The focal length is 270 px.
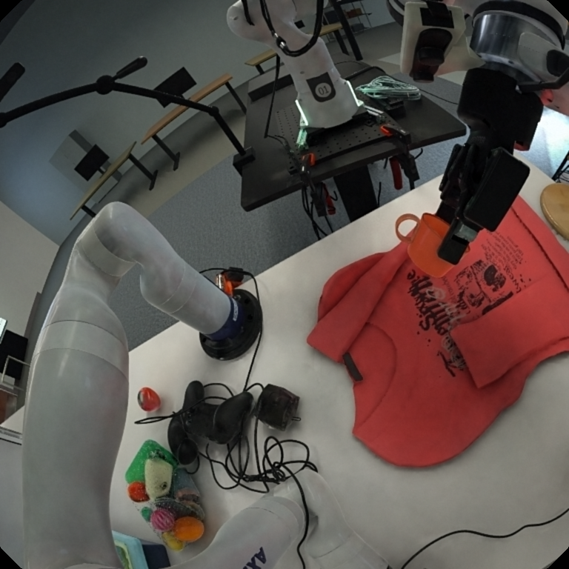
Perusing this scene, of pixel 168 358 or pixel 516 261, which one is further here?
pixel 168 358

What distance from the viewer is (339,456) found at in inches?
13.41

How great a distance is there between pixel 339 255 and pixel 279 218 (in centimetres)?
134.7

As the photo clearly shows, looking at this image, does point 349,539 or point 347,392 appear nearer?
point 349,539

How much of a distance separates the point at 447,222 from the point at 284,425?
1.130ft

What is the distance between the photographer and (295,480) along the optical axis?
29.0 centimetres

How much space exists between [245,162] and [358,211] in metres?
0.371

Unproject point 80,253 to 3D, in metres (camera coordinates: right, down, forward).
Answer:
(-0.271, -0.042, 0.281)

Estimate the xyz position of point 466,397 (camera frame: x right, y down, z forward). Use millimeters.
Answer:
(258, 160, 294)

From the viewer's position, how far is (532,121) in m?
0.114

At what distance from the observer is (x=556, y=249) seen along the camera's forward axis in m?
0.294

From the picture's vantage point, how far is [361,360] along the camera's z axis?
397 millimetres

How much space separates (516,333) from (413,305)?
0.596ft

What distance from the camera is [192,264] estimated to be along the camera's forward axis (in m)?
2.019

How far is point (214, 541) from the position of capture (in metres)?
0.133

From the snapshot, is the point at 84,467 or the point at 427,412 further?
the point at 427,412

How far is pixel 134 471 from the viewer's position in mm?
394
